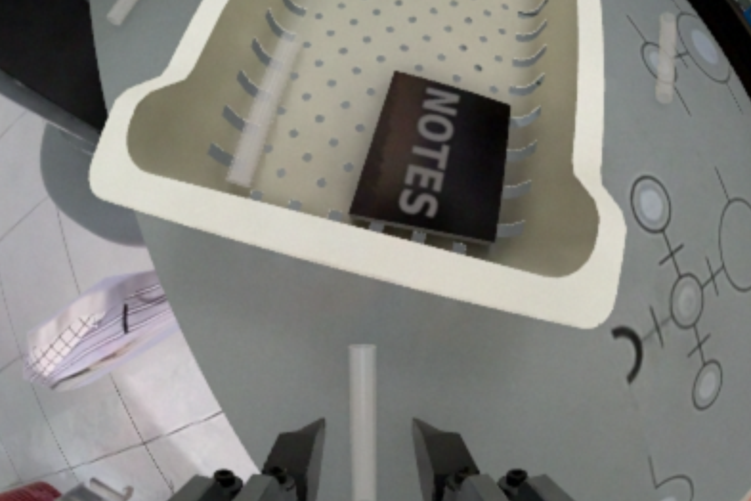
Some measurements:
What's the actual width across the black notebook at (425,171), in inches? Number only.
2.6
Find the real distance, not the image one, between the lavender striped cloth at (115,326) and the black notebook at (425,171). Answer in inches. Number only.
30.0
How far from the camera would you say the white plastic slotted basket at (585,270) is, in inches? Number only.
4.1
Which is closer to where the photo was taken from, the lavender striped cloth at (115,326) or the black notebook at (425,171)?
black notebook
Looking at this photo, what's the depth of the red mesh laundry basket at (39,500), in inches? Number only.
27.6
